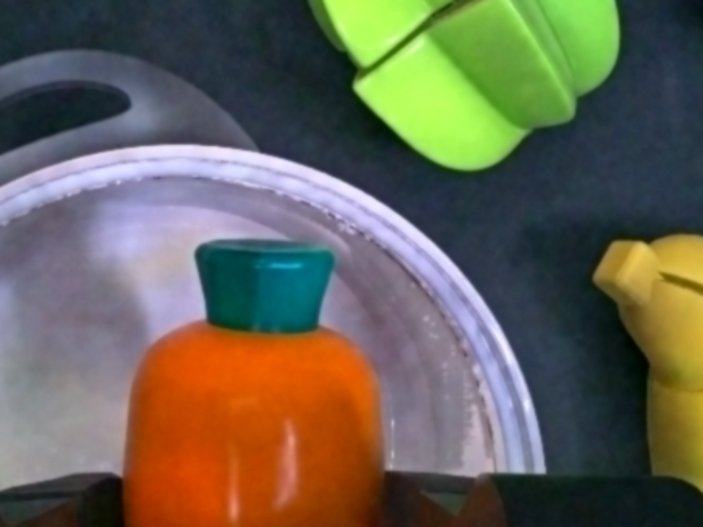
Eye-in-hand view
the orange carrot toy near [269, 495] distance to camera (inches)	5.6
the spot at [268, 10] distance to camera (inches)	8.8
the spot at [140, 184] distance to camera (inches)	8.2
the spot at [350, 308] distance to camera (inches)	8.9
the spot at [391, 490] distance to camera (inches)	6.1
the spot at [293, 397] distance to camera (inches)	5.6
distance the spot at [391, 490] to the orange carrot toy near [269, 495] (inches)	0.9
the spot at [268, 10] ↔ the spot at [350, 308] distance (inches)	2.4
